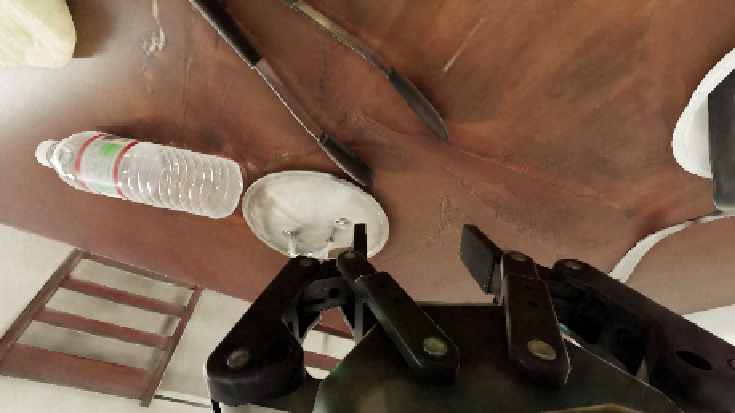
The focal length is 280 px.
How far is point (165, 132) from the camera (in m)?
0.294
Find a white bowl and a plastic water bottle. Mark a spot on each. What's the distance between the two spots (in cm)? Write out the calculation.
White bowl: at (686, 135), depth ~ 19.8 cm
Plastic water bottle: at (136, 175), depth ~ 26.6 cm
Offset in the image plane ~ 44.0 cm
Depth offset = 26.6 - 19.8 = 6.8 cm
Distance = sqrt(offset in the image plane**2 + depth offset**2) = sqrt(44.0**2 + 6.8**2) = 44.5 cm
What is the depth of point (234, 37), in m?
0.201
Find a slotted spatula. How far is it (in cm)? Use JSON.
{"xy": [732, 189], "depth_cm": 20.2}
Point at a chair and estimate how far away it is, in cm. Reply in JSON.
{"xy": [101, 381], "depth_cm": 81.0}
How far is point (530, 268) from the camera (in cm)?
11.0
